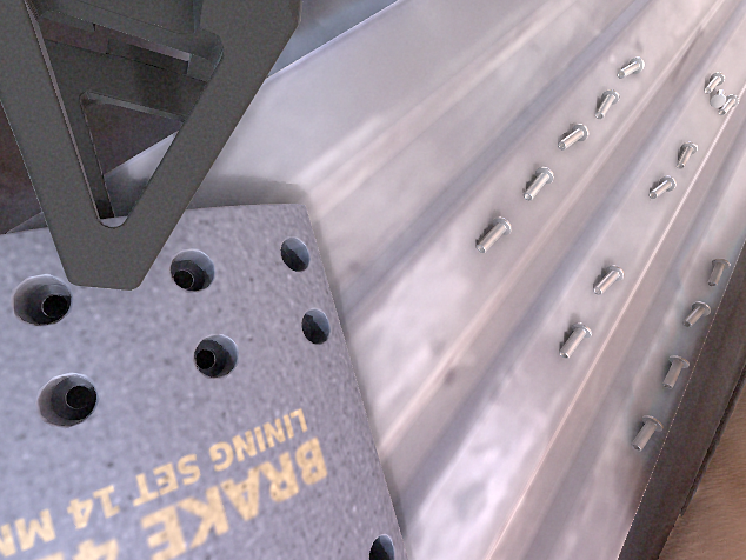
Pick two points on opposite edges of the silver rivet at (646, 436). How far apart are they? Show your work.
Actual span ~ 2.3 cm
Edges: (640, 450), (655, 417)
Span in the image = sqrt((655 - 640)**2 + (450 - 417)**2) = 36 px
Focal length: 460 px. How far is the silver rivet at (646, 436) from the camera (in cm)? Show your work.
Distance from the camera = focal length * actual span / span in the image = 460 * 2.3 / 36 = 29.4 cm
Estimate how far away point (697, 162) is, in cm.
39.6
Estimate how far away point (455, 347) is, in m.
0.242
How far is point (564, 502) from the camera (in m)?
0.260
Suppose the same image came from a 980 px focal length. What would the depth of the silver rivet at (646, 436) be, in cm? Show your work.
Distance from the camera = focal length * actual span / span in the image = 980 * 2.3 / 36 = 62.6 cm
